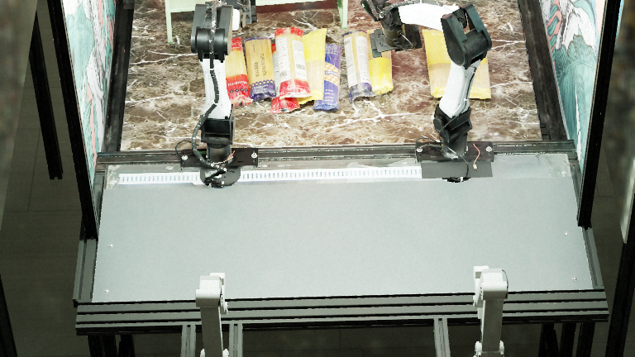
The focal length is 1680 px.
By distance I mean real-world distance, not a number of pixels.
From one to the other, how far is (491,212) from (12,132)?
1.297 meters

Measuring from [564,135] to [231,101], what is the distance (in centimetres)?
88.5

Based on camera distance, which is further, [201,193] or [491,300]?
[201,193]

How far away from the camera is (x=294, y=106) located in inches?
175.11

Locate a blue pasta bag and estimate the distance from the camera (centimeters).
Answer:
(335,55), 458.1 centimeters

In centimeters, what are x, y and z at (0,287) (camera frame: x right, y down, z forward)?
(-80.7, 27.9, 427.2)

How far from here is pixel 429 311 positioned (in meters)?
3.942

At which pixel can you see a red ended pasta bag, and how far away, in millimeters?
(288,41), 4571 millimeters

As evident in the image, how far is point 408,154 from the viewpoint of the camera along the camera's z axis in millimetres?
4339

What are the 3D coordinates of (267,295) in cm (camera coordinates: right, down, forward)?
(-11.9, 27.7, 398.1)

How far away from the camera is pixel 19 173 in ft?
17.754

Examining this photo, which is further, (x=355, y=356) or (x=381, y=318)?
(x=355, y=356)

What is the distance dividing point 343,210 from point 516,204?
0.432 metres

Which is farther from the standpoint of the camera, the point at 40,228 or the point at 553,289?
the point at 40,228

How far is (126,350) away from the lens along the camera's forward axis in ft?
15.295

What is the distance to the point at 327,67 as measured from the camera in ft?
14.898

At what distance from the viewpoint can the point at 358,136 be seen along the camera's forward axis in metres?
4.387

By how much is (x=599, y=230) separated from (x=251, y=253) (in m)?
1.510

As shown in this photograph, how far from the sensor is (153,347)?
4.872 metres
